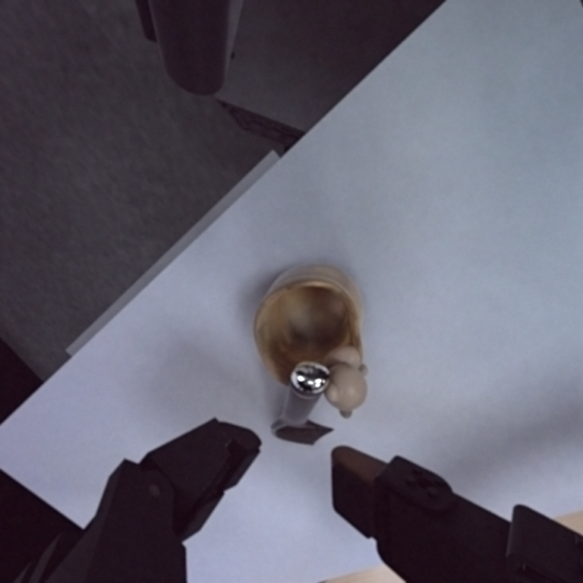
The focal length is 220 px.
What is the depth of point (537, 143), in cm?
15.7
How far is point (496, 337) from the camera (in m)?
0.202
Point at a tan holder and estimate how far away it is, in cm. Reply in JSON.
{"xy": [291, 332], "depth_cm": 21.0}
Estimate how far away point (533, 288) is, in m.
0.186
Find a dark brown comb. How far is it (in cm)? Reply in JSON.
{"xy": [296, 414], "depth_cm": 15.0}
